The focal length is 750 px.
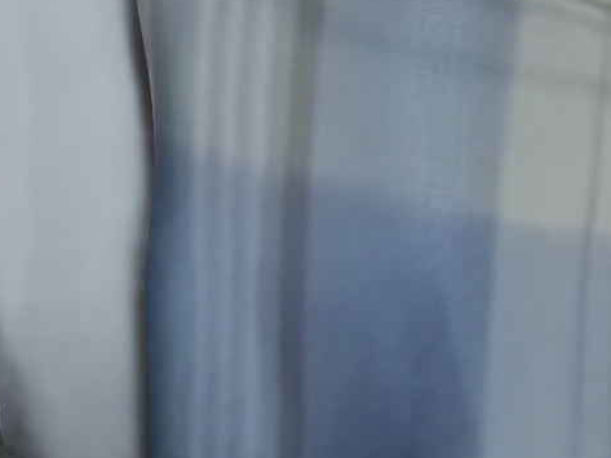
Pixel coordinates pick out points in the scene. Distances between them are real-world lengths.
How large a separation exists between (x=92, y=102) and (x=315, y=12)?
57mm

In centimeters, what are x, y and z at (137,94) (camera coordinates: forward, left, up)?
(18.4, 3.7, 3.1)

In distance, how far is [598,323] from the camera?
0.17m

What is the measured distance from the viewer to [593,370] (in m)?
0.17

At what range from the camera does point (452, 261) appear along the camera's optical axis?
0.539ft

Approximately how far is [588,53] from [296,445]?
11.2 cm

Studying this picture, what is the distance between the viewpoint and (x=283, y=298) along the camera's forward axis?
15.4cm

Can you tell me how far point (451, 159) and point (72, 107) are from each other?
8.5 centimetres

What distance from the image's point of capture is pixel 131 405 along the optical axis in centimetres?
18.2

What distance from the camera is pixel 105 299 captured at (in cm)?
18.2

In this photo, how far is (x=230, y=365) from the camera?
0.493 feet

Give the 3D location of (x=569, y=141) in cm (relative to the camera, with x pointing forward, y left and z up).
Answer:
(16.9, -6.2, 2.1)

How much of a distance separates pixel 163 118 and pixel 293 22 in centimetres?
3.2

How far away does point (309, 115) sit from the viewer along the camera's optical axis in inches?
6.14

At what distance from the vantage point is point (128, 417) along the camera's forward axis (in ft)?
0.60

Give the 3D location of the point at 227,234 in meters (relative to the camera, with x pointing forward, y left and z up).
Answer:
(0.150, 0.014, -0.001)
